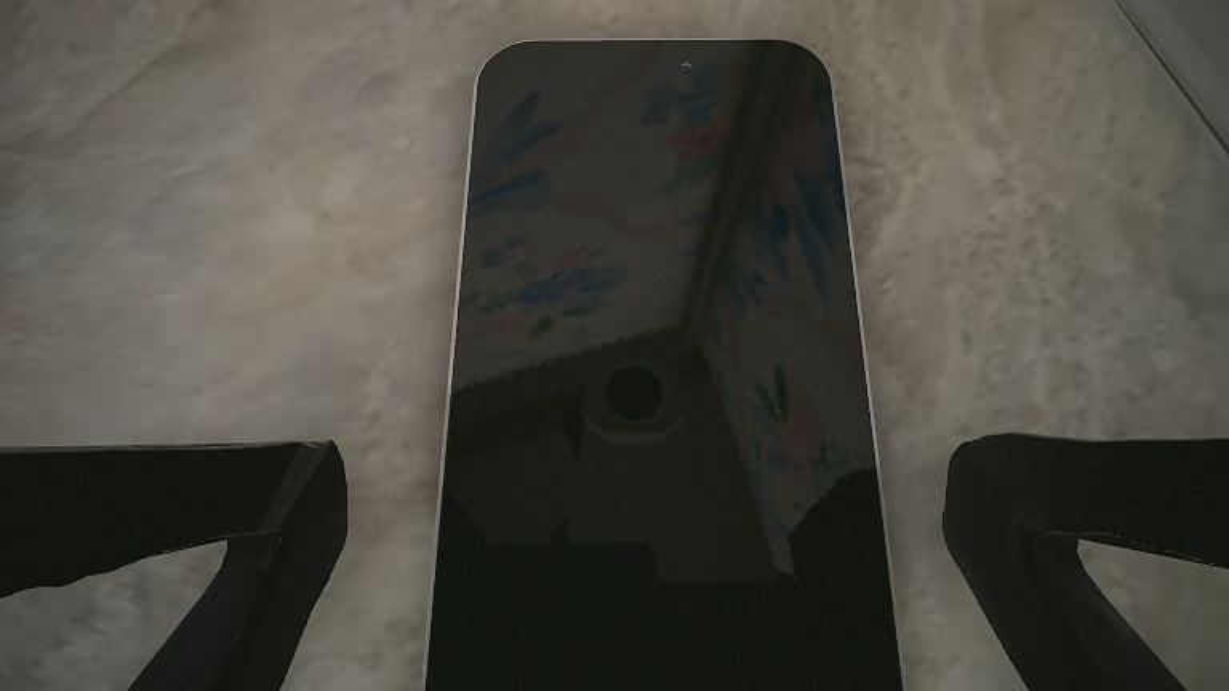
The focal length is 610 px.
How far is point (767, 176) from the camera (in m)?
0.116
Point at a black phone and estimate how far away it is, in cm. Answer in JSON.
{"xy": [708, 549], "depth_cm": 9.7}
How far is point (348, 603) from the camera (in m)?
0.103
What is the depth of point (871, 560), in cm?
9.6
